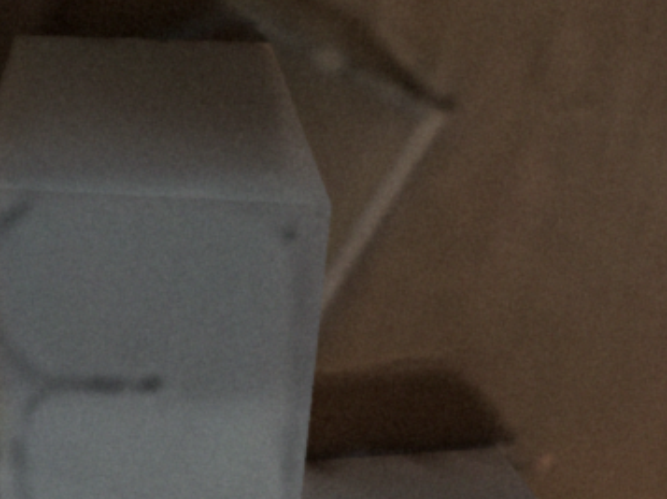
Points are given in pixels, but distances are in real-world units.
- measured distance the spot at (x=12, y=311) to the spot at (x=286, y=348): 3 cm.
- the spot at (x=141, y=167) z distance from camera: 14 cm.
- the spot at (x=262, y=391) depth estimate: 14 cm.
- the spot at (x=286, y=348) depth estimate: 14 cm.
